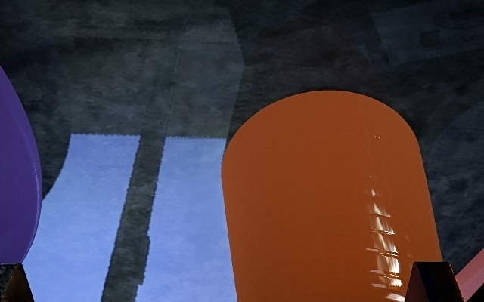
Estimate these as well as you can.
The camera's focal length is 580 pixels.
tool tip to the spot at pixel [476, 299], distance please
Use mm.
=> It measures 183 millimeters.
